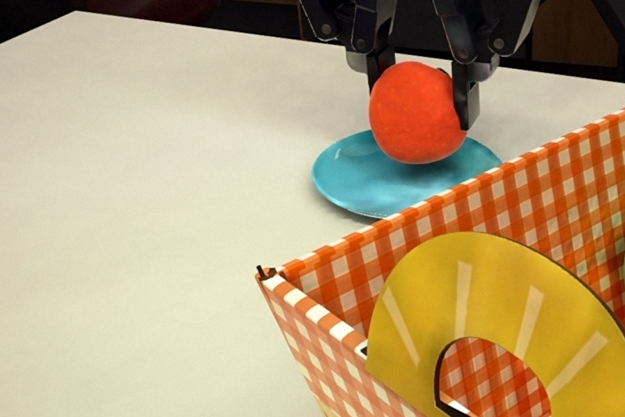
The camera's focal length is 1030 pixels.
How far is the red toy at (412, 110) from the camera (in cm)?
51.0
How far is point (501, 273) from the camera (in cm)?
22.7
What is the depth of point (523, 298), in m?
0.222
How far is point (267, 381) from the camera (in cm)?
39.8
